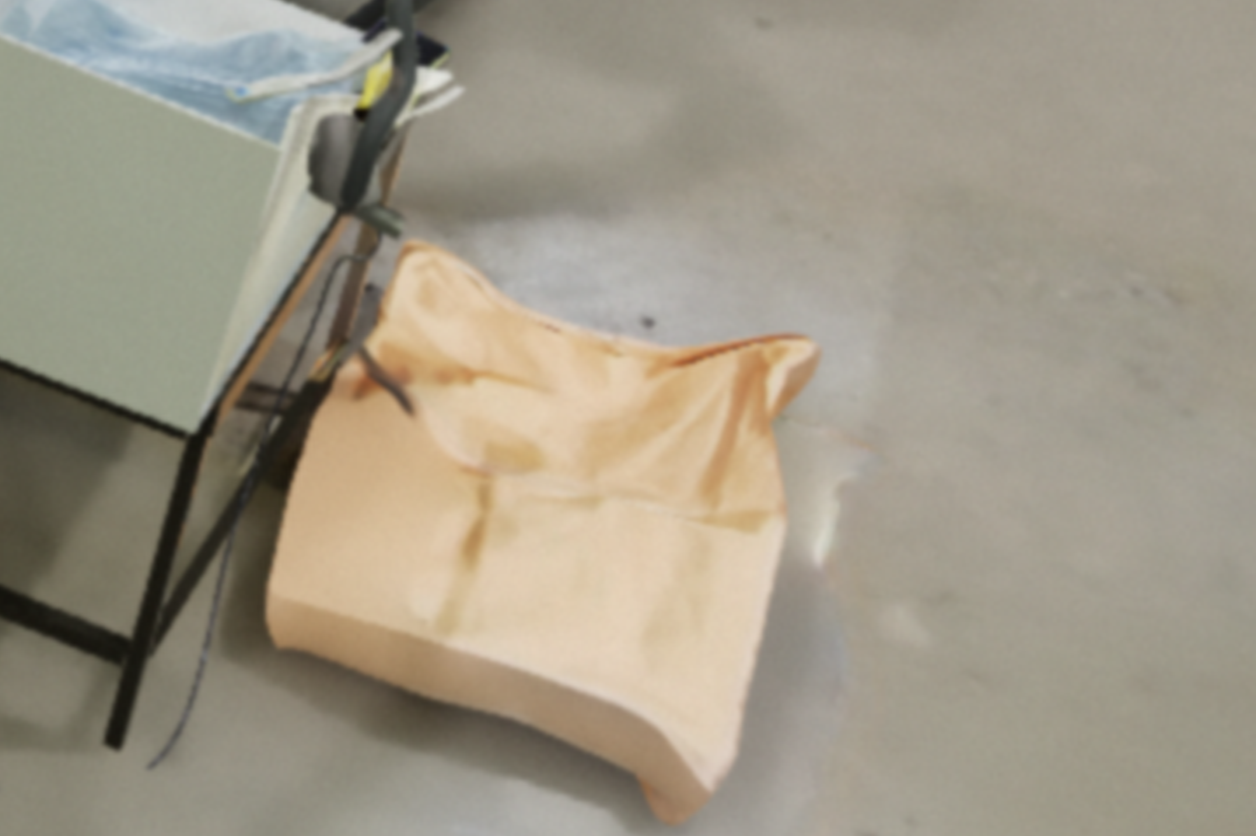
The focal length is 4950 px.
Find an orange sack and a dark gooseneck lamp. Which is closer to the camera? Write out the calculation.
Orange sack: pixel (463, 484), depth ≈ 478.2 cm
Dark gooseneck lamp: pixel (344, 173), depth ≈ 419.7 cm
Comparison: 419.7 < 478.2
Closer: dark gooseneck lamp
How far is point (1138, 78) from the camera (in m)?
5.787
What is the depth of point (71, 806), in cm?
447.2
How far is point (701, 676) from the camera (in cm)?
462.6
